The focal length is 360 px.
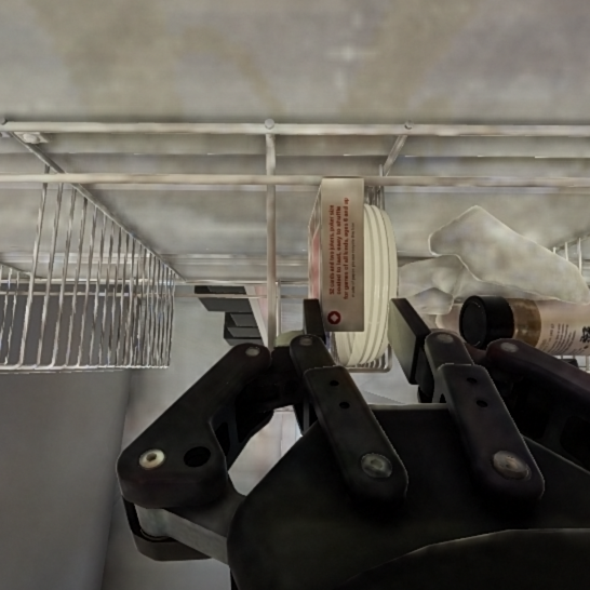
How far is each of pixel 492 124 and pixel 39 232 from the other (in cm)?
23.8

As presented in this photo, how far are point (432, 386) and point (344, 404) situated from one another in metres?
0.053

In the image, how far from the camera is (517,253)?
0.724ft

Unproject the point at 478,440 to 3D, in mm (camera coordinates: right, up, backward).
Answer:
(38, -31, -77)

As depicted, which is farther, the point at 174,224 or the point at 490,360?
the point at 174,224

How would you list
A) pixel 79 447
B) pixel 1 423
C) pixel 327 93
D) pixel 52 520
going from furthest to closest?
pixel 79 447, pixel 52 520, pixel 1 423, pixel 327 93

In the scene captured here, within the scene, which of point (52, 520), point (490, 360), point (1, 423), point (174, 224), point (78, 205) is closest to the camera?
point (490, 360)

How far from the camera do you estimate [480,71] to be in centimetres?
14.5

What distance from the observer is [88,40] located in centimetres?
12.9

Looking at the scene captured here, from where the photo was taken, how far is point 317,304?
0.516 ft

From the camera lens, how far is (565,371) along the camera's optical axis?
107mm

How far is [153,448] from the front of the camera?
0.260 feet

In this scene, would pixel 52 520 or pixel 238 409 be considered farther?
pixel 52 520

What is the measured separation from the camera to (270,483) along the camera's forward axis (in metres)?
0.074

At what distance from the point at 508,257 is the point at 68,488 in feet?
4.871

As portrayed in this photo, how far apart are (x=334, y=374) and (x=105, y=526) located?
71.19 inches

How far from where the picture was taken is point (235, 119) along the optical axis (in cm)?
17.0

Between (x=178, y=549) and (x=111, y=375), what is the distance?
1.609m

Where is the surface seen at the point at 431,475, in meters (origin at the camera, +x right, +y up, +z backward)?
(0.028, -0.038, -0.076)

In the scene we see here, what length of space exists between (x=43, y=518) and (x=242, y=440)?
137.1 cm

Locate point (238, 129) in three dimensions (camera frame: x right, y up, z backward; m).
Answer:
(-0.027, 0.077, -0.170)

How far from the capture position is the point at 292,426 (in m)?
1.595
